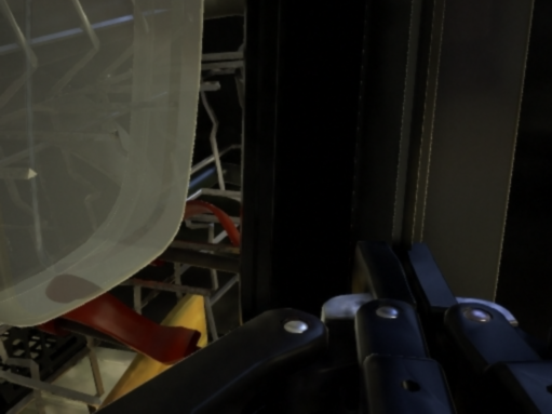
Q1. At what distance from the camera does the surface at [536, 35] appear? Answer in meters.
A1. Approximately 0.877 m.

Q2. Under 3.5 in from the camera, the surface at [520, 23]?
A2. No.

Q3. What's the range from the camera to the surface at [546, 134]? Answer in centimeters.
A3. Approximately 91.7 cm.

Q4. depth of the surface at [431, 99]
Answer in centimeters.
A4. Approximately 16.3 cm.

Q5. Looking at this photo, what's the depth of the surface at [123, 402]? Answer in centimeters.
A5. Approximately 9.6 cm.

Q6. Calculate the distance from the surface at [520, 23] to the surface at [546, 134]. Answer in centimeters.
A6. Approximately 80.8 cm.

